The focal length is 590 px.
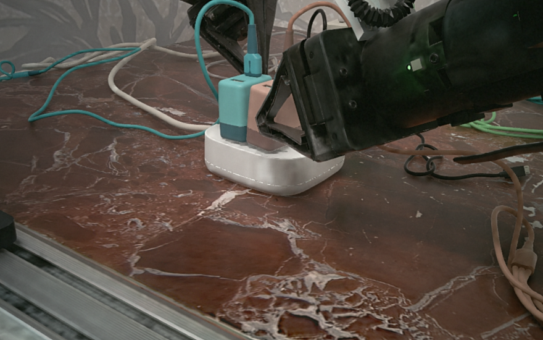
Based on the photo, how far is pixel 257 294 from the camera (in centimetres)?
33.2

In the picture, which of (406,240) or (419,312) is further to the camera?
(406,240)

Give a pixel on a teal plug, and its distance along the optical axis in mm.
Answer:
(235,128), 450 mm

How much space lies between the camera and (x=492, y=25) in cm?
25.5

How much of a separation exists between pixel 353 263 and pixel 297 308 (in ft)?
0.190

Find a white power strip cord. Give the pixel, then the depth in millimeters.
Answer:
(147,108), 600 millimeters

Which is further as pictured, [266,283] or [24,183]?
[24,183]

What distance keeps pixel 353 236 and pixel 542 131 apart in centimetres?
28.3

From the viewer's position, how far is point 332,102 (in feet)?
1.017

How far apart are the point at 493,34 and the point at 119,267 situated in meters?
0.240

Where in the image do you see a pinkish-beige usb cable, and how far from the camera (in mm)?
(522, 269), 351 mm

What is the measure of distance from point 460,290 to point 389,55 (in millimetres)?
143

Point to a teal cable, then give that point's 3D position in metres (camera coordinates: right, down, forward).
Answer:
[16, 75], at (-0.305, -0.113, 0.715)

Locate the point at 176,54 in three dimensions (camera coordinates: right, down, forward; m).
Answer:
(-0.129, -0.156, 0.806)

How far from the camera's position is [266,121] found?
0.387 m

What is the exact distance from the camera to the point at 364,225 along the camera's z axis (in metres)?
0.407

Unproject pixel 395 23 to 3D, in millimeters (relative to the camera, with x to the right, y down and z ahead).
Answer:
(66, -78, 315)

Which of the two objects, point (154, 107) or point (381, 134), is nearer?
point (381, 134)

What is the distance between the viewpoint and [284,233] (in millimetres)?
395

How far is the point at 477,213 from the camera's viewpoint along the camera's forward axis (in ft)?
1.407

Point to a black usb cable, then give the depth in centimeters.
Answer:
(432, 170), 48.4 centimeters

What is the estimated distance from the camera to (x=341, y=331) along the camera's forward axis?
30.5 centimetres
